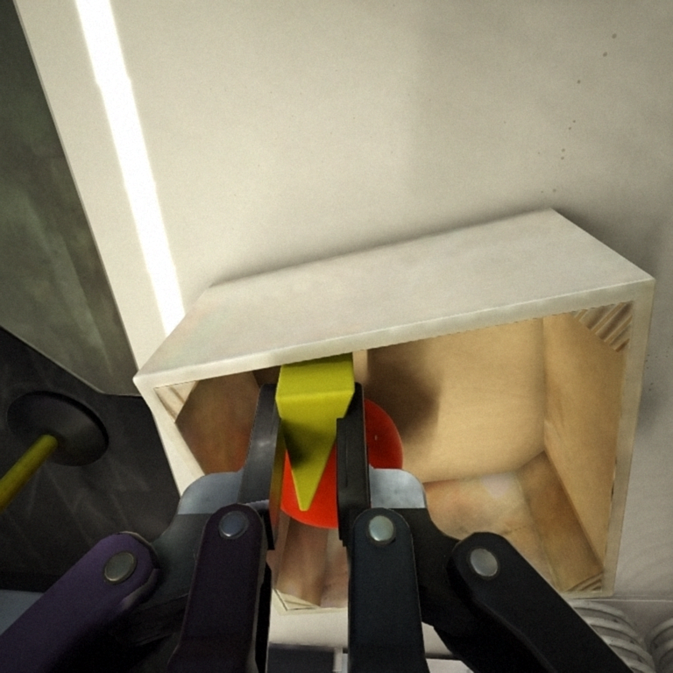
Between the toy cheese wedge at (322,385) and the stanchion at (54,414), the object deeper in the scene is the stanchion.
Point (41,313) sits 121.2 centimeters from the camera.
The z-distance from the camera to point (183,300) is 17.5 centimeters.
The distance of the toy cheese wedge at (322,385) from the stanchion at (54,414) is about 158.4 centimeters.
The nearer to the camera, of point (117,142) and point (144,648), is point (144,648).
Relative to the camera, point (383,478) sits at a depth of 9.4 centimeters.
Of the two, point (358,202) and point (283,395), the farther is point (358,202).
